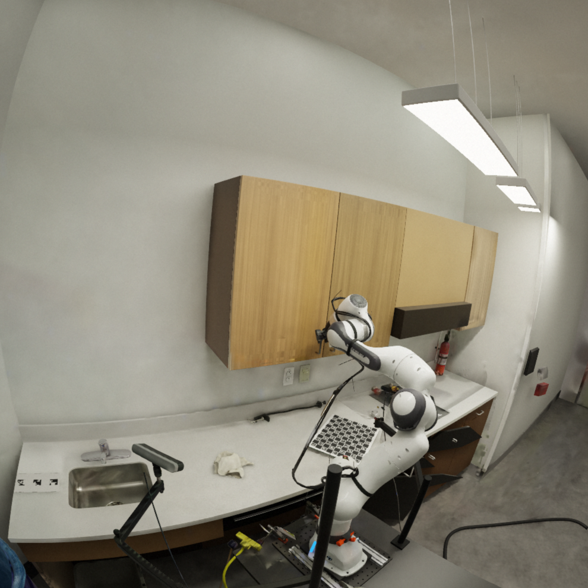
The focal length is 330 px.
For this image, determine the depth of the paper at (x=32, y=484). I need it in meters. 0.88 meters
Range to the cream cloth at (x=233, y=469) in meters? 1.29 meters
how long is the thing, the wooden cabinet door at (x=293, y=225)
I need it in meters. 0.76 meters
